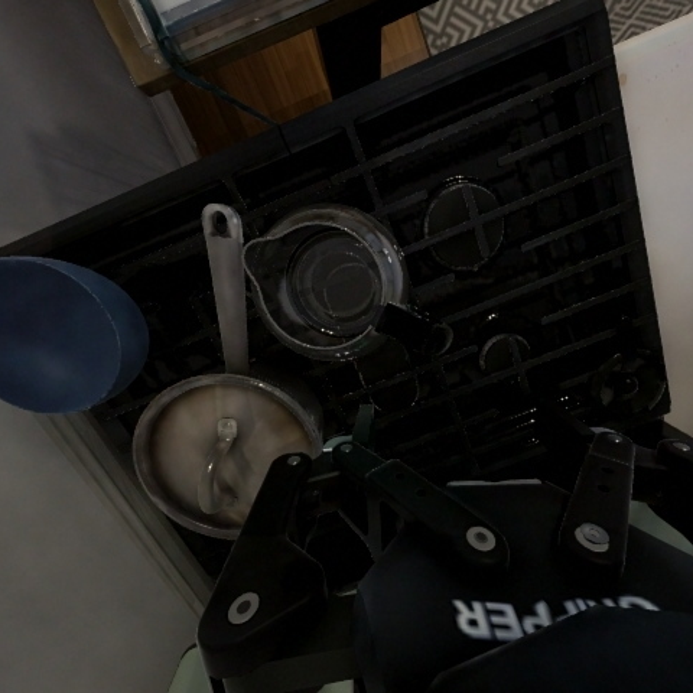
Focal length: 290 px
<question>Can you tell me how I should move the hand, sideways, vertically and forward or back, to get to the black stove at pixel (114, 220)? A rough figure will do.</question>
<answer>It needs 35cm left, 14cm up and 20cm forward.</answer>
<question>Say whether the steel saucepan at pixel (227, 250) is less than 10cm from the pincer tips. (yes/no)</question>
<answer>no</answer>
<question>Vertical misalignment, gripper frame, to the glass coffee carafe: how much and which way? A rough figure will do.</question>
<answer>Roughly 5cm up.</answer>
